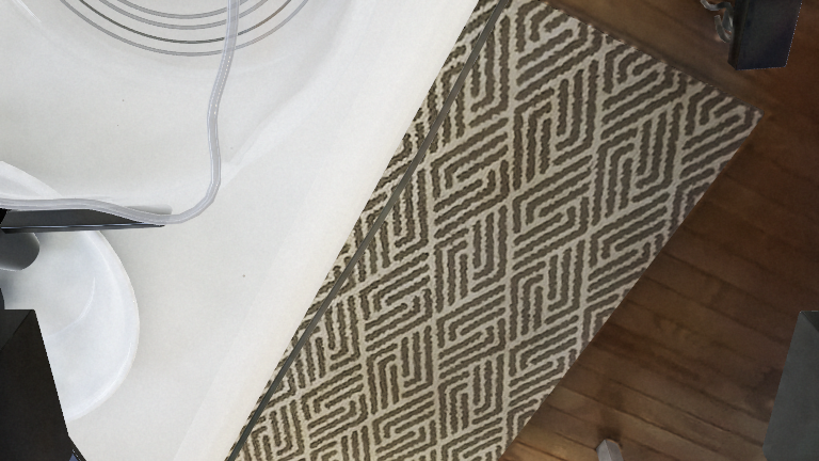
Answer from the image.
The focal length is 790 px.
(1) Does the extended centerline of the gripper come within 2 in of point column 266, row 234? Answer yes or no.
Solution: No.
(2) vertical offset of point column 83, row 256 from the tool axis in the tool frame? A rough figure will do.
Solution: Move the gripper 4 in down.
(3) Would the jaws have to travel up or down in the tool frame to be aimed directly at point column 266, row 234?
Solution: Move down.
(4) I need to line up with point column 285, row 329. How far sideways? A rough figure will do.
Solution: 2 in to the left, approximately.
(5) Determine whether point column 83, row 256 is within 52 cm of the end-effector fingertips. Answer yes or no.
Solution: Yes.
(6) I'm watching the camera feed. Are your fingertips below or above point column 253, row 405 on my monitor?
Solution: The fingertips appear above point column 253, row 405 in the camera image.
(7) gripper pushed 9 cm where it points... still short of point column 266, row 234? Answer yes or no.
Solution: Yes.
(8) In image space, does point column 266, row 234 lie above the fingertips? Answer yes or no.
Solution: Yes.
